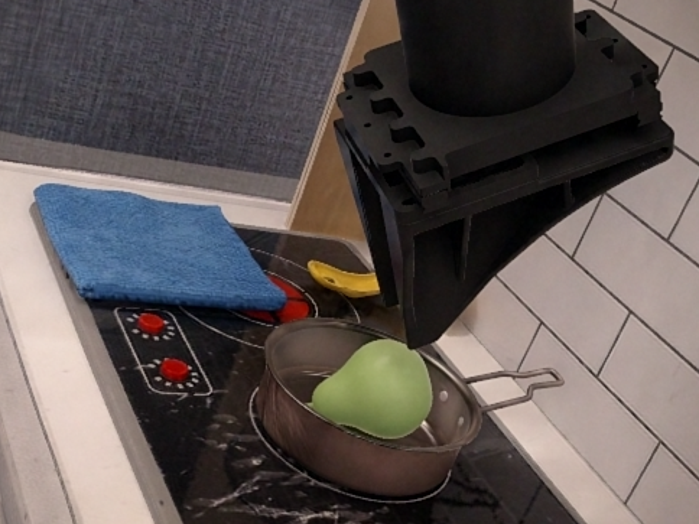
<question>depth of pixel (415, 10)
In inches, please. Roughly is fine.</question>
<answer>14 inches</answer>
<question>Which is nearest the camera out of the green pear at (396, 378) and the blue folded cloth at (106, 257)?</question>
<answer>the green pear</answer>
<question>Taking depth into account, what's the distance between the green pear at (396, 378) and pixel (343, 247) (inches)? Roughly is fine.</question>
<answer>8 inches</answer>
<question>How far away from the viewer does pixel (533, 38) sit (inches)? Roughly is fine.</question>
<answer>14 inches</answer>
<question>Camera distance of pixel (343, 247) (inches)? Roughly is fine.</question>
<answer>26 inches</answer>
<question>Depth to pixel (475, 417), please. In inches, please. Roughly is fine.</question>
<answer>19 inches</answer>
